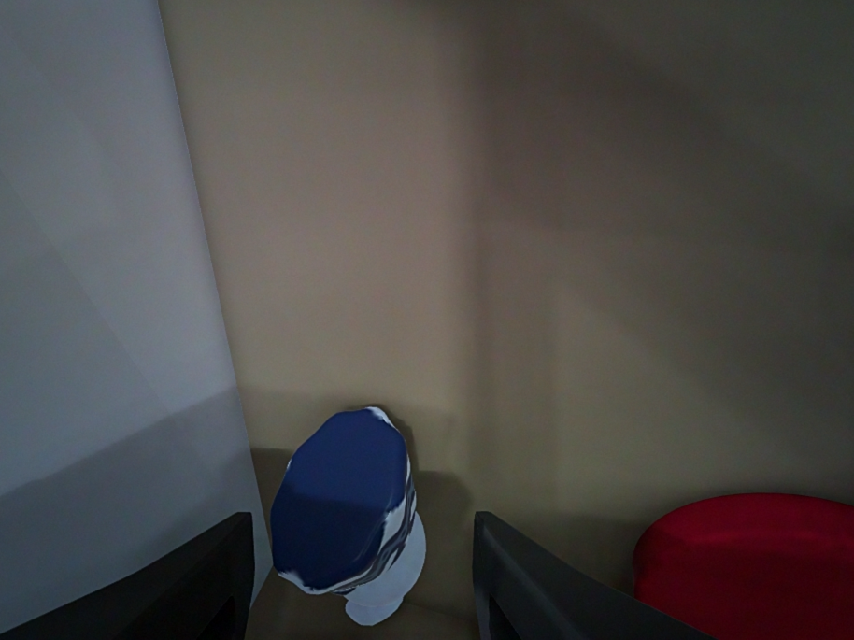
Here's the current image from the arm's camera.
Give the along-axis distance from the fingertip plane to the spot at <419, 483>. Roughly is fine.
About 1 centimetre
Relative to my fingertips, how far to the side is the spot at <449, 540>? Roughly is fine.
Right by 2 centimetres
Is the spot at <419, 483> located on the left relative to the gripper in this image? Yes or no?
No
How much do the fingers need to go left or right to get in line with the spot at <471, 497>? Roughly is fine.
Right by 2 centimetres
